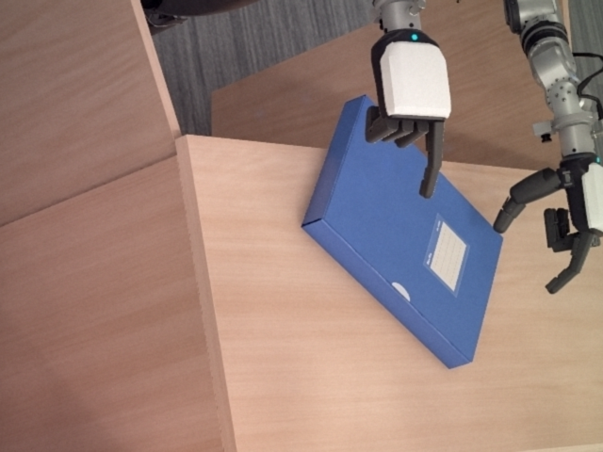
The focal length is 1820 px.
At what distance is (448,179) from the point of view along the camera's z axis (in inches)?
100.94

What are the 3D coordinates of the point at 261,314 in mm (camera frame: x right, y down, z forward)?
(-49, 107, 2204)

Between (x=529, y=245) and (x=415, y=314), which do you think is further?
(x=529, y=245)

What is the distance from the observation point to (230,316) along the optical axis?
216.3cm

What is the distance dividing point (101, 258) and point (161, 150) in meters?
0.167

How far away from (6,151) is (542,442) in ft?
2.790

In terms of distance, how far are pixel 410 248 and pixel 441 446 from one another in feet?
0.871

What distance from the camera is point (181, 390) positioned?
2.179 meters

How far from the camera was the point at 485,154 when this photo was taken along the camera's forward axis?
3006mm

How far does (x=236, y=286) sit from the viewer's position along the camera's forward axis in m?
2.185

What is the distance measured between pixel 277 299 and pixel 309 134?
1.115 m

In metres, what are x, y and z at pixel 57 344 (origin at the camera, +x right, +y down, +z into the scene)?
(-0.312, 0.151, 2.332)

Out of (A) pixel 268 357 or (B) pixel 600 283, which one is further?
(B) pixel 600 283

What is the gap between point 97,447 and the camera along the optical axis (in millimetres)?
2275

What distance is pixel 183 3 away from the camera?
2978mm

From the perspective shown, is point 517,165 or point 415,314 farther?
point 517,165

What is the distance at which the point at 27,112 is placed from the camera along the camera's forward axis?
2.360 m
